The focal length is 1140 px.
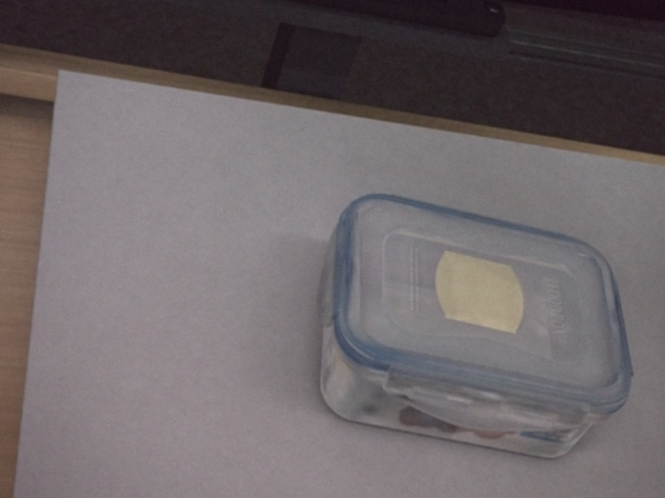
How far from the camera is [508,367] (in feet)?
1.459

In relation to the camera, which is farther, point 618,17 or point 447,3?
point 618,17

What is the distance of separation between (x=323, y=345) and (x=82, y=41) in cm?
109.8

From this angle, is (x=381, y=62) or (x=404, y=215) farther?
(x=381, y=62)

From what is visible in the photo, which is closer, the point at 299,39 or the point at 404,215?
the point at 404,215

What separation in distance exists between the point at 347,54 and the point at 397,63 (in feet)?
3.131

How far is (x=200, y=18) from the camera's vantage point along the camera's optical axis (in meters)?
1.583

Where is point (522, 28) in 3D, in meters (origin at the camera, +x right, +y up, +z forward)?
(0.286, 0.331, 1.711)

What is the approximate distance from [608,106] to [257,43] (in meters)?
0.540

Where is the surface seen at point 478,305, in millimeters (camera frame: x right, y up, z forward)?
(59, -23, 461)

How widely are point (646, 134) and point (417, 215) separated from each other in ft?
4.228

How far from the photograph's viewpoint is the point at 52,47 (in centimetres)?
146.2

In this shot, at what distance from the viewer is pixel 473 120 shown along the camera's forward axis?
5.248ft

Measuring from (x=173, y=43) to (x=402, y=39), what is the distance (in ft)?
2.989

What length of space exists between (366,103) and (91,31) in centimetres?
37.8

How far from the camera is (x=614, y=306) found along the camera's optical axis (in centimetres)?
48.1

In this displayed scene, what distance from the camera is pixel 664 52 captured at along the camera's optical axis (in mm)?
1776

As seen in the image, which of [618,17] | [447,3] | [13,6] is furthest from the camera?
[618,17]

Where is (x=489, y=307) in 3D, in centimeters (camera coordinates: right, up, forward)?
(6.4, -2.4, 46.2)

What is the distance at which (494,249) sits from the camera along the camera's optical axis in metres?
0.486

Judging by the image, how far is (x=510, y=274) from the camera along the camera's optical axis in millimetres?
478

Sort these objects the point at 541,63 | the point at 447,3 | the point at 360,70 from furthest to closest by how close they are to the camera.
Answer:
1. the point at 541,63
2. the point at 360,70
3. the point at 447,3

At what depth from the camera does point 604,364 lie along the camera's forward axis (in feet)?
1.509
